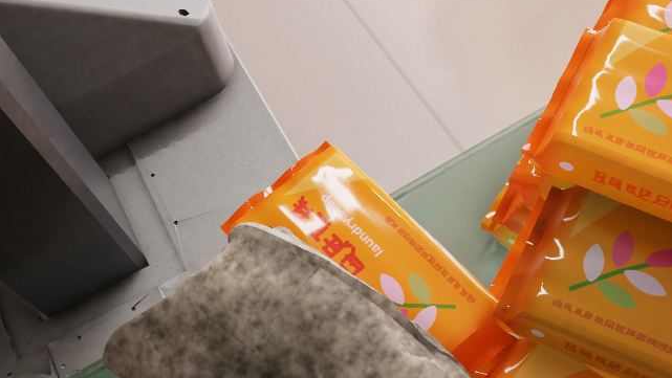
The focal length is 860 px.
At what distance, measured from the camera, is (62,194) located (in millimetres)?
717

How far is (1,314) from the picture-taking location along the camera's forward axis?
870mm

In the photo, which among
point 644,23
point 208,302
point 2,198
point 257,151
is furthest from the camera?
point 257,151

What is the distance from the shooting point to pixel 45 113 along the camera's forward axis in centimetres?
72.5

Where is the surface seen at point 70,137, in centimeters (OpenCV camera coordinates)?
(-24.6, -4.8, 79.9)

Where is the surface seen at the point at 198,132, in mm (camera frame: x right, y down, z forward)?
(-150, -62, 941)

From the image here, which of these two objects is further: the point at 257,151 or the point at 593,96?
the point at 257,151

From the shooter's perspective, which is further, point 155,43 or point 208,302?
point 155,43

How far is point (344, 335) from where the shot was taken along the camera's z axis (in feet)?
1.026

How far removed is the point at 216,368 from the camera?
326mm

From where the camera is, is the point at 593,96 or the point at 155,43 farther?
the point at 155,43

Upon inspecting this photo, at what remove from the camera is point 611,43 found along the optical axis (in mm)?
335

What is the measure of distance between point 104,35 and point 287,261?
574 mm

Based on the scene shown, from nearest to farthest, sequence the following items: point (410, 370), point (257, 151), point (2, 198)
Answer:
1. point (410, 370)
2. point (2, 198)
3. point (257, 151)

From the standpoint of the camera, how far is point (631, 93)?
1.061 feet

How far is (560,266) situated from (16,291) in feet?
2.005

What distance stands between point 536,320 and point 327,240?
9.8cm

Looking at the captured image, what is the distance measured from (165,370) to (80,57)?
1.868ft

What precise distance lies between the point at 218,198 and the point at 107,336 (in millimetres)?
179

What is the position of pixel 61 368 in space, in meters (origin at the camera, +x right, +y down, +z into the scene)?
(-0.267, 0.175, 0.834)

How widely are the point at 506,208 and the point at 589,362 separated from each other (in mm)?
111

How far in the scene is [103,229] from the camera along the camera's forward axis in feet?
2.582

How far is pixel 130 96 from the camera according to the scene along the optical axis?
893 mm
